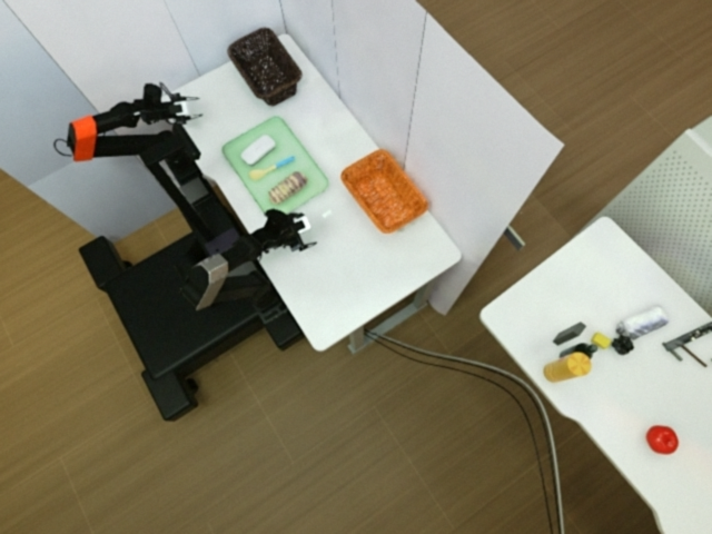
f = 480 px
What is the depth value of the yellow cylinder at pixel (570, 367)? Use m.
1.34
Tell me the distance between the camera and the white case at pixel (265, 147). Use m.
1.79
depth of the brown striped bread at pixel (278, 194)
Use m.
1.71
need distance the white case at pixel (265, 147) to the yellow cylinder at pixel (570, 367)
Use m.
1.26
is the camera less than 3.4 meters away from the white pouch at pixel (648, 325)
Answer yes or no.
yes
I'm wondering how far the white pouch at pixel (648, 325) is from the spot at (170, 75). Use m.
1.93
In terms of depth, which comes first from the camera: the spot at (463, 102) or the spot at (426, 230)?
spot at (463, 102)
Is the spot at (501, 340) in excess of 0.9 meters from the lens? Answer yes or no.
yes
